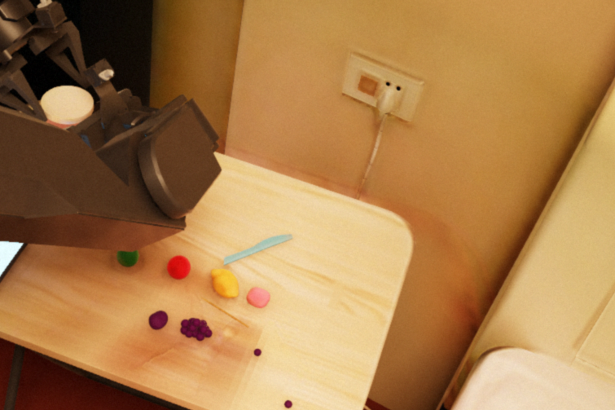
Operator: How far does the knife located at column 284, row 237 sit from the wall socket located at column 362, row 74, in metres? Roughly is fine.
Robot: Estimated: 0.3 m.
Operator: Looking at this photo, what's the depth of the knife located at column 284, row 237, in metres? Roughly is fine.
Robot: The camera is 1.2 m from the knife located at column 284, row 237.
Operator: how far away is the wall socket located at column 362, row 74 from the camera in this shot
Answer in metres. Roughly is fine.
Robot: Roughly 1.3 m from the viewpoint.
